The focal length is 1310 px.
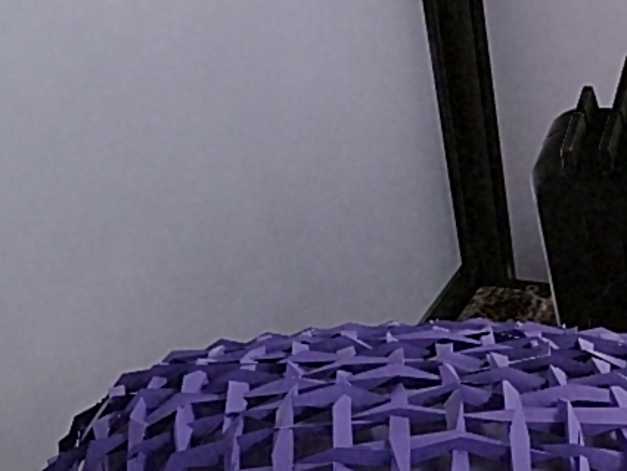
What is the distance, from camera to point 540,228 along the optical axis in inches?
7.73

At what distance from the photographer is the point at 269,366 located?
61 millimetres

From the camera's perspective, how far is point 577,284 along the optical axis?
199 millimetres

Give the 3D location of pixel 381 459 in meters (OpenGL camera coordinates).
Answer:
(0.003, -0.009, -0.050)

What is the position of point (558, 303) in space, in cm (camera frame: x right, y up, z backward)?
(3.8, -1.1, -20.4)

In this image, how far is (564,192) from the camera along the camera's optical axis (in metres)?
0.187

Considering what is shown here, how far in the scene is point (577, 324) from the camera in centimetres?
20.6

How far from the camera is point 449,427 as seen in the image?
5.1 centimetres

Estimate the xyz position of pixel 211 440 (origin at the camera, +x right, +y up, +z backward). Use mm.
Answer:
(-4, -9, -56)

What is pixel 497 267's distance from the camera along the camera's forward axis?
3.208 ft

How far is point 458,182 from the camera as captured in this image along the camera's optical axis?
37.47 inches

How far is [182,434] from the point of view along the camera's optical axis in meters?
0.054
